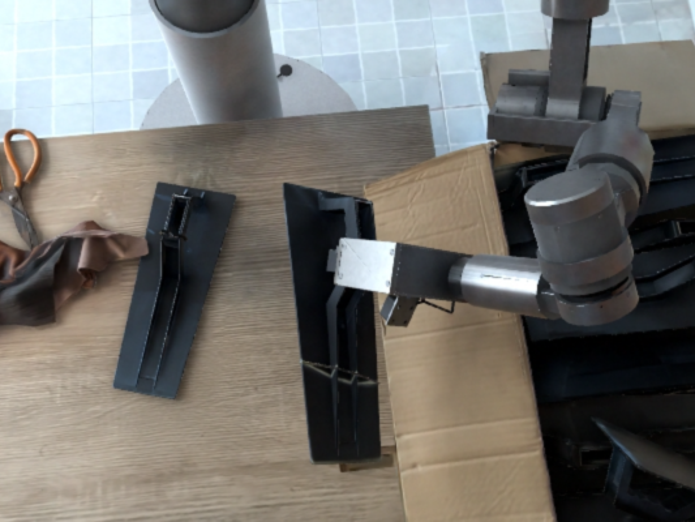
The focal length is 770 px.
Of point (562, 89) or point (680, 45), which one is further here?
point (680, 45)

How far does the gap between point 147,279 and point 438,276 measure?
55.2cm

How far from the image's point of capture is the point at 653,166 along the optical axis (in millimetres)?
972

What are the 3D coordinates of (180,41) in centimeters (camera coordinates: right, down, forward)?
(-23.1, -30.4, 106.8)

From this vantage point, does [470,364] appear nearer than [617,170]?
No

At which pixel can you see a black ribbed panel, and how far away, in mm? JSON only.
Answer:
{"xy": [325, 358], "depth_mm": 813}

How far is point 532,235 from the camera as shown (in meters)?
0.977

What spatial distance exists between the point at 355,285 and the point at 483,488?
0.302 meters

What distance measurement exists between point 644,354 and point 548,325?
0.142 metres

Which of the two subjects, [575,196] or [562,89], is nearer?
[575,196]

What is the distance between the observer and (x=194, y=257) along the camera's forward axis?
3.604 ft

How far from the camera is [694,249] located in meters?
0.974

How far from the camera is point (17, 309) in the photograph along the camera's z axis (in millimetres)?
1061

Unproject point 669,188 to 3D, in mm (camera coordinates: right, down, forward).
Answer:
(400, -90, 958)

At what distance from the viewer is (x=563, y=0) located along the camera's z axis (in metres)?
0.741

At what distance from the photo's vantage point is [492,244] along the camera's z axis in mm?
917

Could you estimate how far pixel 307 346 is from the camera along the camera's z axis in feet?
2.636

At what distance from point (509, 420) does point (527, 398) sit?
32 millimetres

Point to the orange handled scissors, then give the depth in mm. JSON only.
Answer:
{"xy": [18, 210], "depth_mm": 1112}
